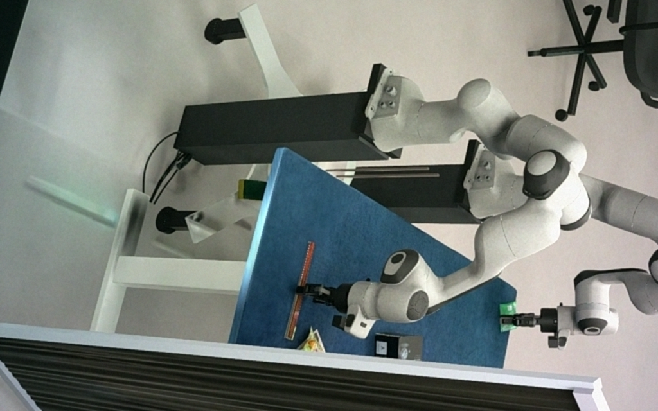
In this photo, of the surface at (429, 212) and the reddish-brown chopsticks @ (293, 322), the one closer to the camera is the reddish-brown chopsticks @ (293, 322).
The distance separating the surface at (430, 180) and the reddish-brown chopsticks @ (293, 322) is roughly 2.8ft.
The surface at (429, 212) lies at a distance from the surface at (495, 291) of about 1.1ft.
